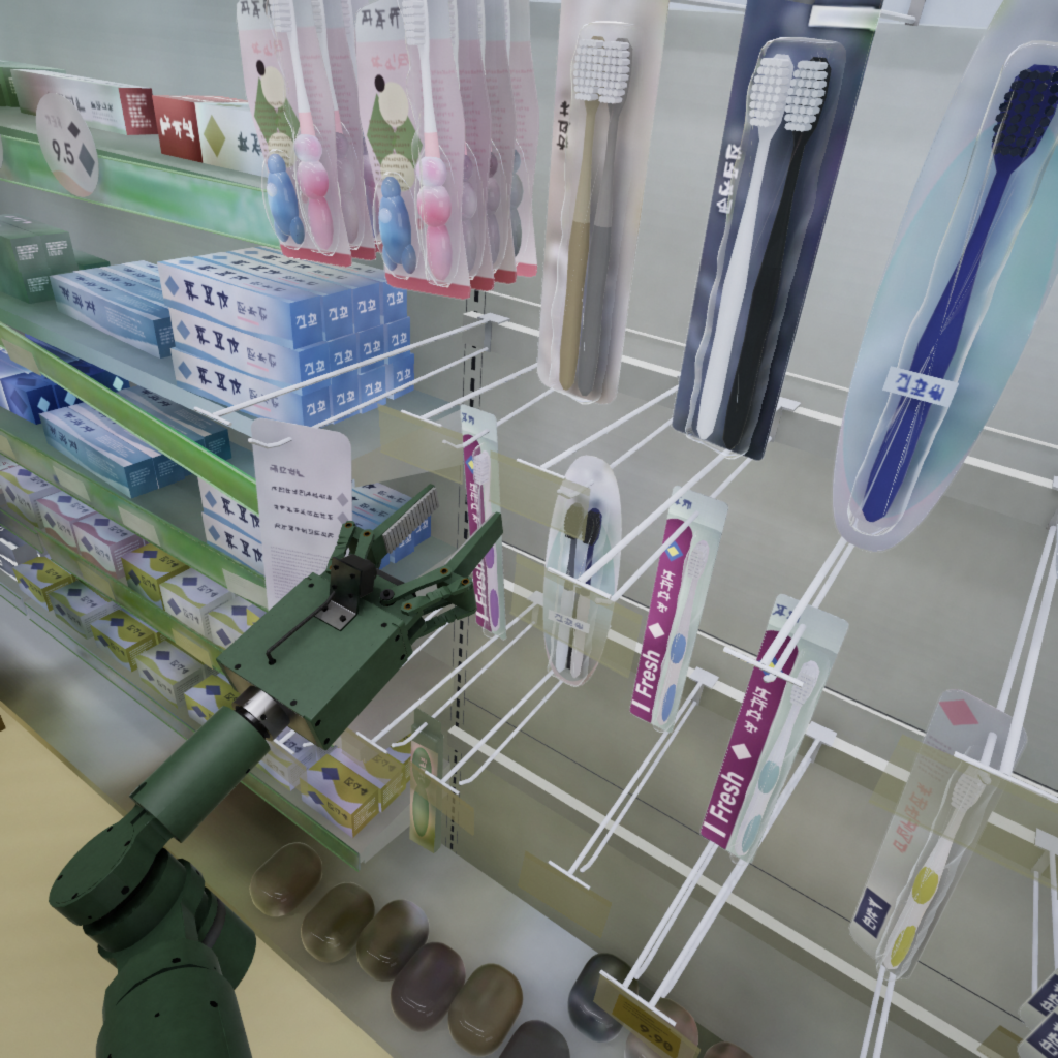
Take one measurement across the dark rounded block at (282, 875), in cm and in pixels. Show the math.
Actual size ≈ 8.8 cm
Opposite edges: (267, 860), (305, 898)
Size in pixels = √((305 - 267)² + (898 - 860)²) = 54 px
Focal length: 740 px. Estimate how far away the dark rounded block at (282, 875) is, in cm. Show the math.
Distance = focal length × actual size / size in pixels = 740 × 8.8 / 54 = 120.6 cm
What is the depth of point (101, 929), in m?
0.414
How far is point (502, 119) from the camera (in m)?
0.452
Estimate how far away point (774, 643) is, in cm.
35.6
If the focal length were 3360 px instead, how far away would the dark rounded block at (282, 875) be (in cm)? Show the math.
Distance = focal length × actual size / size in pixels = 3360 × 8.8 / 54 = 547.6 cm
